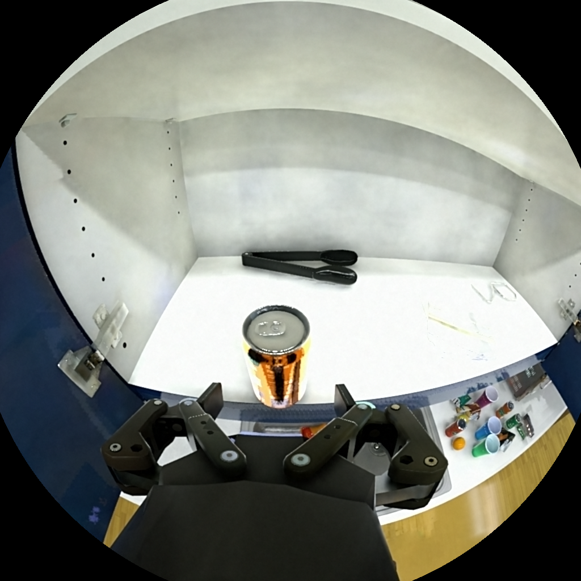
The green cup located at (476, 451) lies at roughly 48.8 centimetres from the camera.
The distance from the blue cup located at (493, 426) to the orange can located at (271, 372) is 113.4 centimetres.
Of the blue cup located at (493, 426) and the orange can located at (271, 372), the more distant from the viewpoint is the blue cup.
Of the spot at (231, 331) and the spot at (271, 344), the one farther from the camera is the spot at (231, 331).
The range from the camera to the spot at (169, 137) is 27.8 centimetres.
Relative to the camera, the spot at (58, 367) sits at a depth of 10.6 centimetres.
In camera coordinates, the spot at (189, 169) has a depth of 35.5 centimetres.
